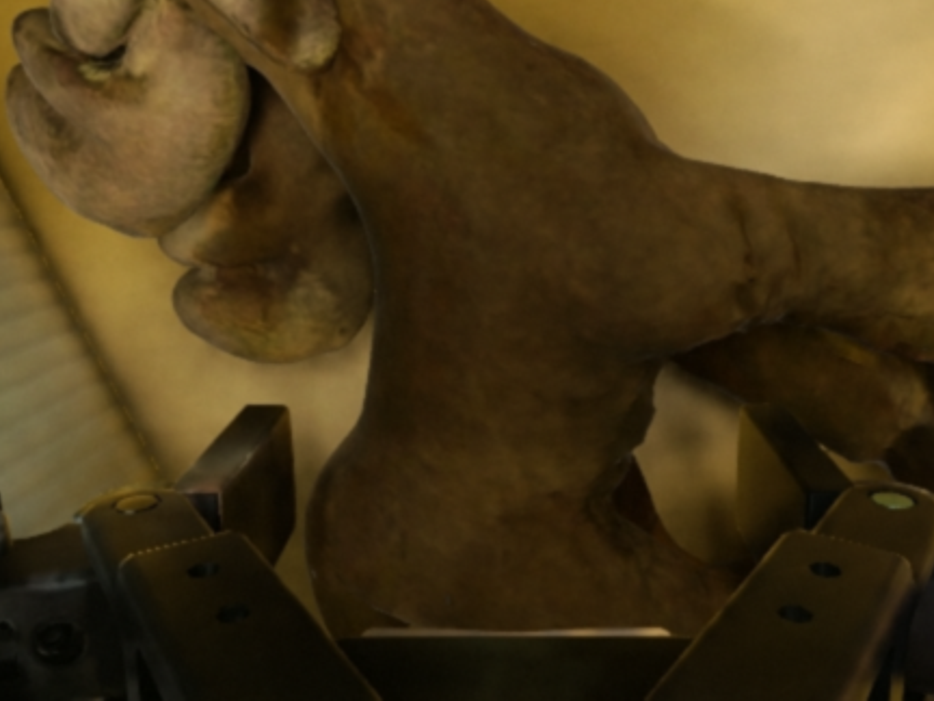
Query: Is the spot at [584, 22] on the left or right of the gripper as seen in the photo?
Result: Right
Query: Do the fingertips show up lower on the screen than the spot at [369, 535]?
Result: No
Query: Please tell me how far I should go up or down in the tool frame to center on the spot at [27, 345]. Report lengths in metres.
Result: Up by 0.012 metres
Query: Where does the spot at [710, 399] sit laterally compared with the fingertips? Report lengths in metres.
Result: Right by 0.041 metres
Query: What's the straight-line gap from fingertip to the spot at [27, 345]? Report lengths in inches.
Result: 4.0 inches
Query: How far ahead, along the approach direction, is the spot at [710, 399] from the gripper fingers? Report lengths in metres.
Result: 0.031 metres
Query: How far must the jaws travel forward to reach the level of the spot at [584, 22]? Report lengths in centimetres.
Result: 3.3 centimetres
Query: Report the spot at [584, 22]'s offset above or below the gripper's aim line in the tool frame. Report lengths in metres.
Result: Up by 0.075 metres
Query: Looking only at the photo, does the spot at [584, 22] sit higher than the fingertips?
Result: Yes
